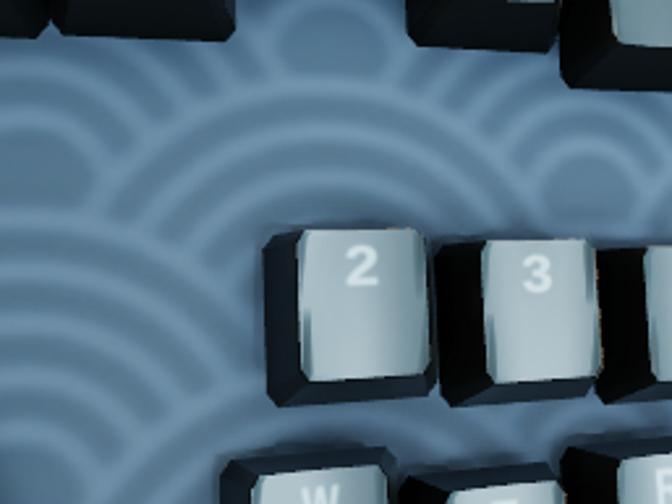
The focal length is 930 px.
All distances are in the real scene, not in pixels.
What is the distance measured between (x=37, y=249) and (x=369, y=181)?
0.034m

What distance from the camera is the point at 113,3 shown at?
0.314 ft

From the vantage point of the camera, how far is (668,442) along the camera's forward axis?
10.0cm

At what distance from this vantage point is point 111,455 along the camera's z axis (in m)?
0.097

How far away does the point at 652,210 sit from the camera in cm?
10.6

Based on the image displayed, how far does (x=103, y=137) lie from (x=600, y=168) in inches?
2.14

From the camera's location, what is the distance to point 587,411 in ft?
0.337

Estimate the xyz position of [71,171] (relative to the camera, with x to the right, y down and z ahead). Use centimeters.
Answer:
(-2.6, -0.8, 9.9)

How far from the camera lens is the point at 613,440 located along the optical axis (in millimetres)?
103

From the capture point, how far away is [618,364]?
0.325ft

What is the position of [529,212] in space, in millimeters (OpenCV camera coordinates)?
(22, -5, 104)

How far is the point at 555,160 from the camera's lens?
0.346 feet

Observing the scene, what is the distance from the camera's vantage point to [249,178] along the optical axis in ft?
0.332

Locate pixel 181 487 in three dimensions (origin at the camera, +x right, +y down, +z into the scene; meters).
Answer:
(-0.015, 0.023, 0.097)
